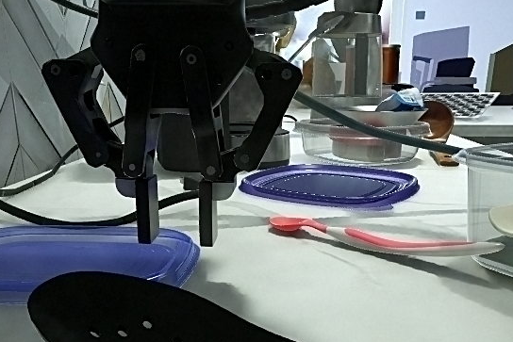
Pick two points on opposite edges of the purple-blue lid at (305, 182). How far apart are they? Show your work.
True span ≈ 17.4 cm
Edge pixels: (245, 176), (413, 195)
Span in the image = √((413 − 245)² + (195 − 176)²) = 169 px
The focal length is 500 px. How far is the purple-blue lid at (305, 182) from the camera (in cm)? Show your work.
Distance = focal length × true span ÷ span in the image = 500 × 17.4 ÷ 169 = 51.5 cm
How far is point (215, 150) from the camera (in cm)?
26.2
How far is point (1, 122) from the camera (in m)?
0.526
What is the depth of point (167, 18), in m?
0.248
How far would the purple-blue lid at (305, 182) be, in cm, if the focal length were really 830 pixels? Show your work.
Distance = focal length × true span ÷ span in the image = 830 × 17.4 ÷ 169 = 85.5 cm
